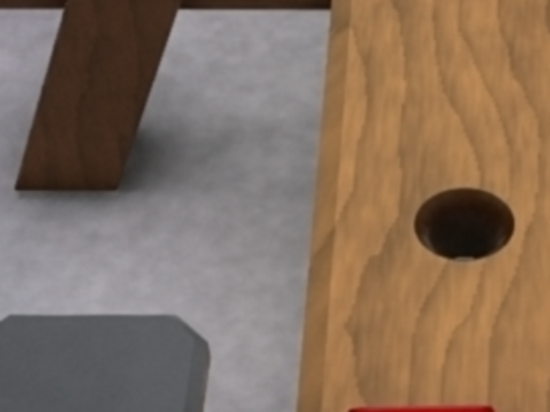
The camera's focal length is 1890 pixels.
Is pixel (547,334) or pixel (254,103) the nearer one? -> pixel (547,334)
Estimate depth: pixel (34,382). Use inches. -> 6.2
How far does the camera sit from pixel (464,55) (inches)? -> 9.4
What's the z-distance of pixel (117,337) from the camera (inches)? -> 6.3
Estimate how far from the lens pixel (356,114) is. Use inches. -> 9.2
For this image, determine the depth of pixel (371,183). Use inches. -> 8.8
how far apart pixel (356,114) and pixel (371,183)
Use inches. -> 0.5
